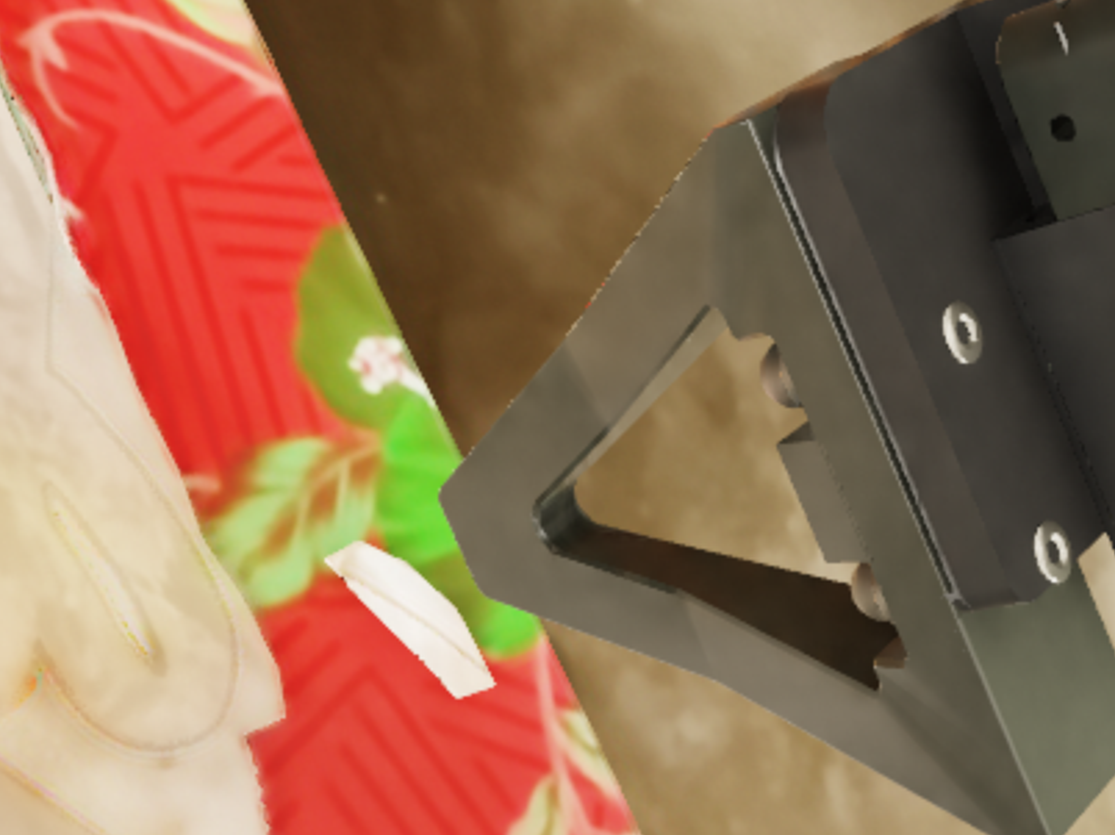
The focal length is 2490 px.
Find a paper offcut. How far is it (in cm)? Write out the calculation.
Position in the image: (439, 636)
Endpoints: (349, 543), (488, 687)
Size in the image = sqrt((488 - 349)^2 + (687 - 543)^2) = 200 px
Real size: about 4.0 cm
Distance from the camera = focal length * real size / size in the image = 2490 * 4.0 / 200 = 49.8 cm
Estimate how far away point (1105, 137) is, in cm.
20.4
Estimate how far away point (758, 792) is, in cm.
98.8
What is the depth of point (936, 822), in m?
1.049
